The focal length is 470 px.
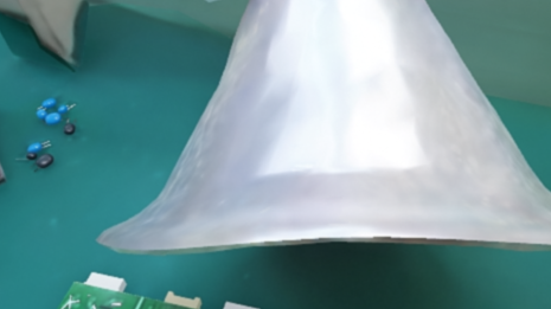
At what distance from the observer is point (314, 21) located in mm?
149

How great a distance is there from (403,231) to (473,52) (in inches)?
11.84

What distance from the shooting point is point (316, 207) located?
4.26 inches

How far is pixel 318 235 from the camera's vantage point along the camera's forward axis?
0.10 meters

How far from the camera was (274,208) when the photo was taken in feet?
0.37

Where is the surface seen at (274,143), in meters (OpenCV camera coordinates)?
(0.000, -0.003, 0.132)

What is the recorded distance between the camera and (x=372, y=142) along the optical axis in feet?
0.40

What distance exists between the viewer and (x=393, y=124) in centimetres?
12.6

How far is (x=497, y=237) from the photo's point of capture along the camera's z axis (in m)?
0.10

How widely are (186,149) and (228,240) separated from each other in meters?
0.07

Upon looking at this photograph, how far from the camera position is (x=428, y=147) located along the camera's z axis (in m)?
0.12

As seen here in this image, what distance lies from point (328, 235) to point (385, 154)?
0.106 ft

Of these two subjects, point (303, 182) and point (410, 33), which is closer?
point (303, 182)

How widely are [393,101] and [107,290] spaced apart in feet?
0.59

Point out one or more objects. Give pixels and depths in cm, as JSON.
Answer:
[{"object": "fume extractor hose", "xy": [360, 113], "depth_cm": 12.8}]

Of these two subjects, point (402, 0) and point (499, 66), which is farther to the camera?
point (499, 66)

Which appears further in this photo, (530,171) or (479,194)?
(530,171)

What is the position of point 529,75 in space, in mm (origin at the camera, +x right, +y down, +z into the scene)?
(191, -59, 336)
